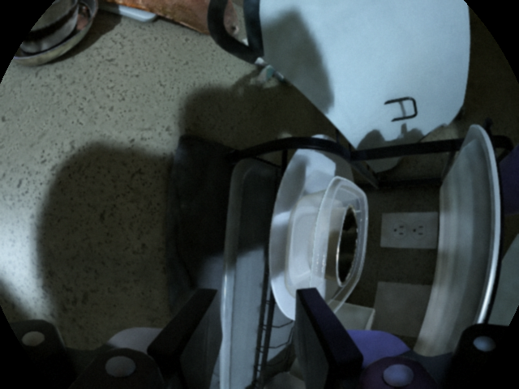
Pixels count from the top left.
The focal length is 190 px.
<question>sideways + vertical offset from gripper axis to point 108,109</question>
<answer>Left: 0.167m; up: 0.142m.</answer>
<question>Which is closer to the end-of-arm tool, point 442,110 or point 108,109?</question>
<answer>Point 108,109.</answer>
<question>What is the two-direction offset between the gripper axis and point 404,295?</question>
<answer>Right: 0.271m; down: 0.134m.</answer>
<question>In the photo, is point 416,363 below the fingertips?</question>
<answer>Yes.</answer>
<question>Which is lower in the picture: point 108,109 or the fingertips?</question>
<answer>The fingertips.</answer>
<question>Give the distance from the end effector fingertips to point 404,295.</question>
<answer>Around 0.367m.</answer>
